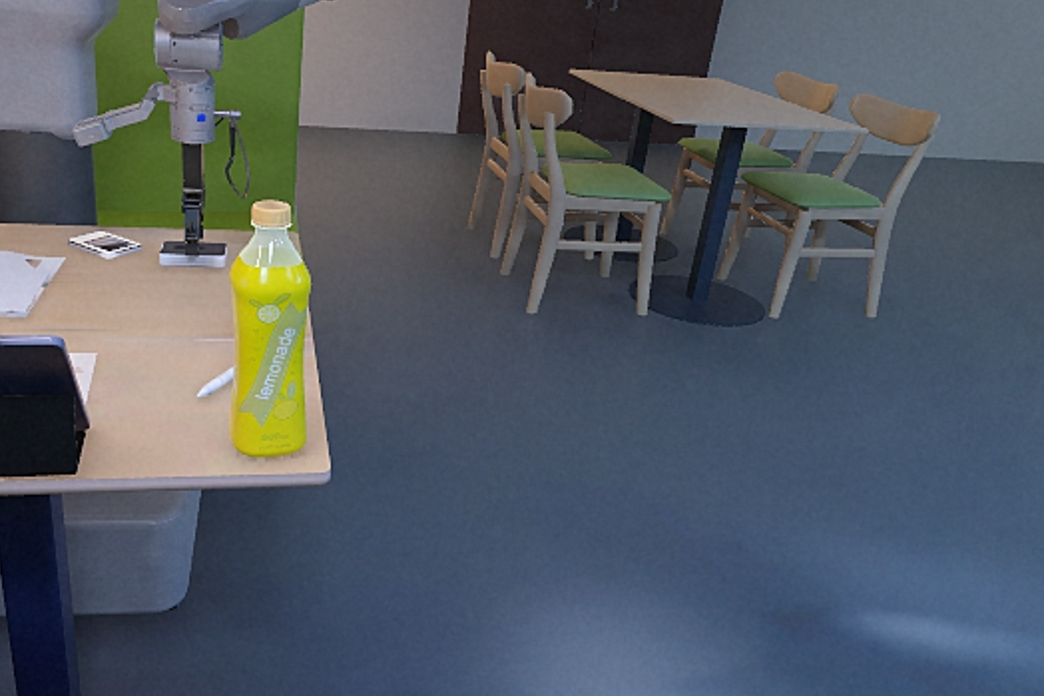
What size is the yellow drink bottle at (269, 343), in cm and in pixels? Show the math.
Actual size ~ 20.5 cm
Edges: (269, 227), (269, 456)
Size in the image = 456 - 227 = 229 px
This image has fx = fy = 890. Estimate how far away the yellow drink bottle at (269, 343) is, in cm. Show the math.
Distance from the camera = focal length * actual size / size in the image = 890 * 20.5 / 229 = 79.7 cm
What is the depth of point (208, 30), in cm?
111.0
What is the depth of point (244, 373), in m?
0.77
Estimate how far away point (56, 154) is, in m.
1.40
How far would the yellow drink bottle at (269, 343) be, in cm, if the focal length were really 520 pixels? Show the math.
Distance from the camera = focal length * actual size / size in the image = 520 * 20.5 / 229 = 46.6 cm
